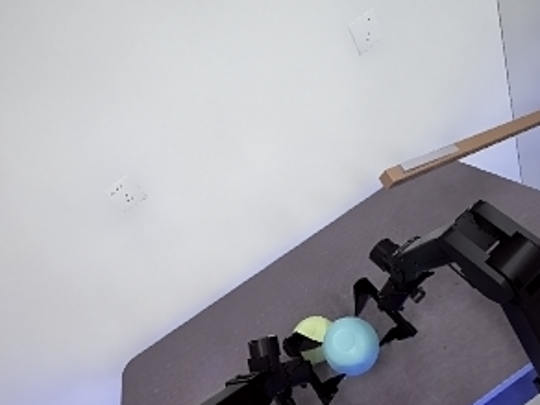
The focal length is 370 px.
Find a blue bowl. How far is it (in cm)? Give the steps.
Pixel: (343, 348)
Endpoints: (351, 318), (351, 375)
Size in pixels = 375 - 318 = 57 px
Physical size ≈ 12.5 cm
Depth = focal length · physical size / size in pixels = 370 · 12.5 / 57 = 81.1 cm
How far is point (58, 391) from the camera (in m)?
1.308
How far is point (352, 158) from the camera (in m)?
1.321
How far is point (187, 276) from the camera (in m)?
1.293
